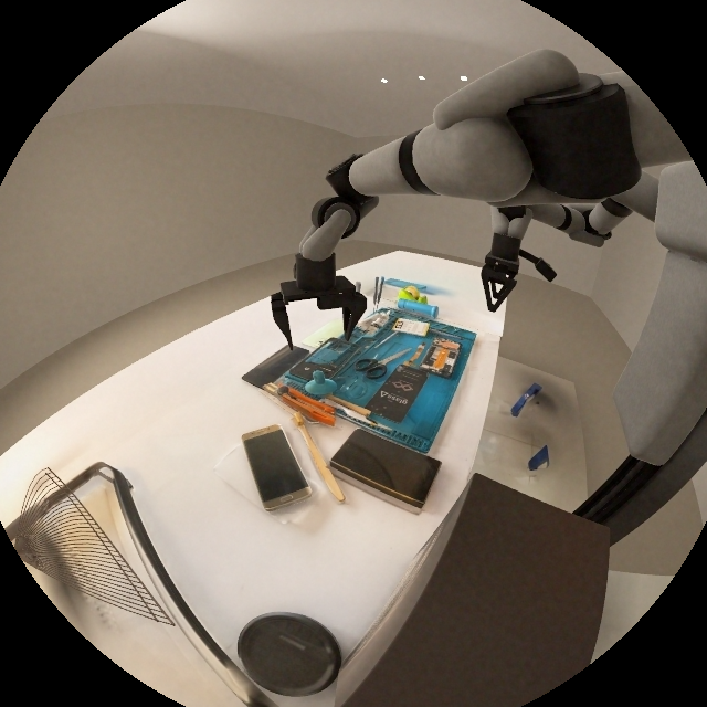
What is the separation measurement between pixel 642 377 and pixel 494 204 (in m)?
0.35

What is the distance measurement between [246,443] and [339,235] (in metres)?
0.32

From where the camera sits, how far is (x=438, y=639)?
62 millimetres

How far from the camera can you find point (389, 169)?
0.20 metres

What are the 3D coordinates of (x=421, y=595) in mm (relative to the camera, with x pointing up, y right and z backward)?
(-107, 30, -82)

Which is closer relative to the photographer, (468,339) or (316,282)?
(316,282)

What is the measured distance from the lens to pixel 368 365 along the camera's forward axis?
554mm

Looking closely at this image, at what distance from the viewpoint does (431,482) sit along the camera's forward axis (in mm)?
319

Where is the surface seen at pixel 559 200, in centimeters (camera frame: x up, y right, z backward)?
(11.1, 14.9, -13.2)

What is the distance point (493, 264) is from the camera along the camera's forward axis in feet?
1.38

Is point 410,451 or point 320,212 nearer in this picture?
point 320,212

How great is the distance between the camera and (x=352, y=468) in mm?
339

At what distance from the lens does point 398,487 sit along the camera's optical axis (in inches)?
12.37

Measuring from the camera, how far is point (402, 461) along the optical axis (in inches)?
13.80

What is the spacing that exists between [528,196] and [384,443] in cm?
35.0

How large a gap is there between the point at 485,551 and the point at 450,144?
9.22 inches

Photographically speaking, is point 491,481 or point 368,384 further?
point 368,384
